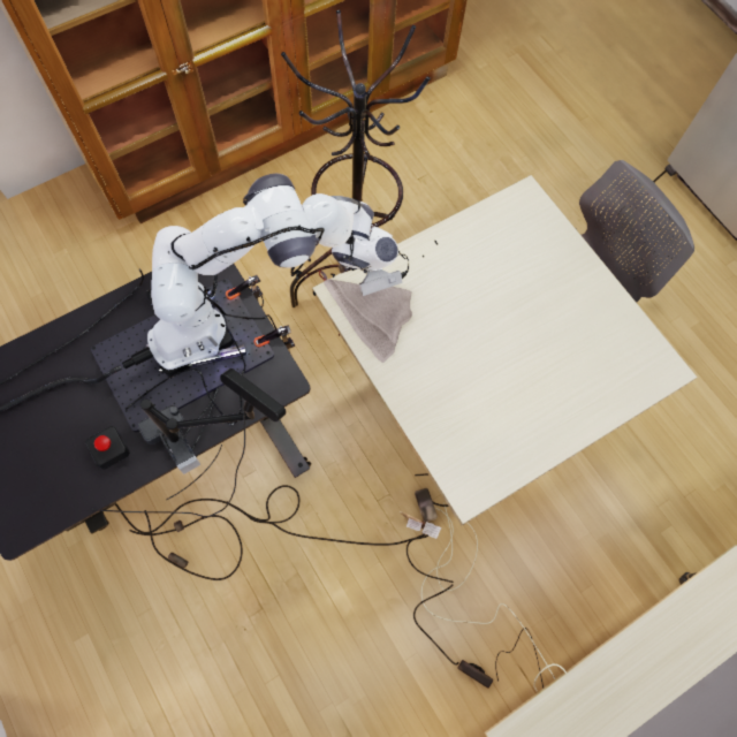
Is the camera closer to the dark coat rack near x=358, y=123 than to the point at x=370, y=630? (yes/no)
yes
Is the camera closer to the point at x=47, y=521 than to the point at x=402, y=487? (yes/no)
yes
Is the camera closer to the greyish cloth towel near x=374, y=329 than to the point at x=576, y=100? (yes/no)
yes
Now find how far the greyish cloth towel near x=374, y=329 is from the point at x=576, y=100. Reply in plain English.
Roughly 7 ft in a straight line.
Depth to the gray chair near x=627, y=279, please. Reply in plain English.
It's about 9 ft away.
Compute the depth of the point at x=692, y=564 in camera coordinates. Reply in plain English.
Roughly 9 ft.
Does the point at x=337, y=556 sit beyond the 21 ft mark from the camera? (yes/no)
no
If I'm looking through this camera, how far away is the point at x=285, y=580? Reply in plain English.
It's about 9 ft away.
